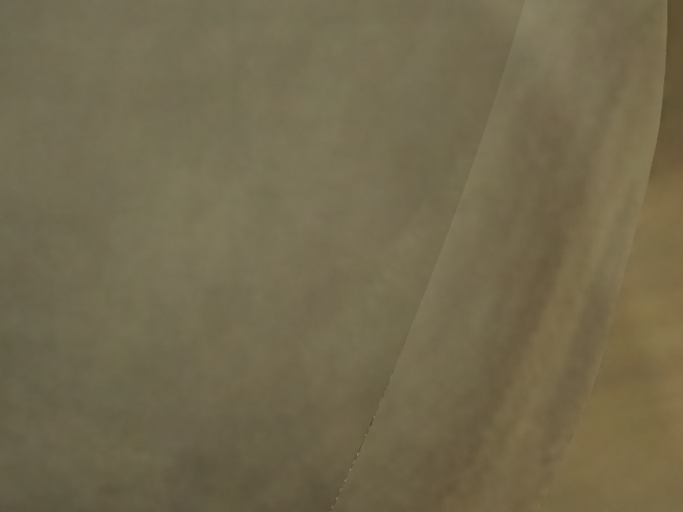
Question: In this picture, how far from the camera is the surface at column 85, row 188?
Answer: 0.109m

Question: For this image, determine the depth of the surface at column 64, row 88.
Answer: 0.109m

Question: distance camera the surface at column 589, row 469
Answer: 0.831m

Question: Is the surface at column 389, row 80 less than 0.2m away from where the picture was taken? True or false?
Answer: true

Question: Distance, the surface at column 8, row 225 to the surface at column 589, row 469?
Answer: 0.764m

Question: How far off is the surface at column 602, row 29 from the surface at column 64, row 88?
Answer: 0.083m

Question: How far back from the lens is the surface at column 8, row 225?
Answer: 0.105m

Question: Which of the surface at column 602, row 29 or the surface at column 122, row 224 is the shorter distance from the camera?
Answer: the surface at column 122, row 224

